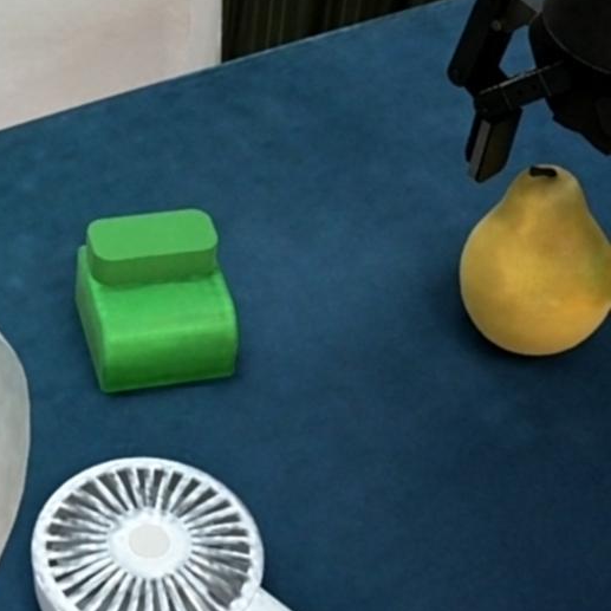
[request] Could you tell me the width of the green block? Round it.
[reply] 7 cm
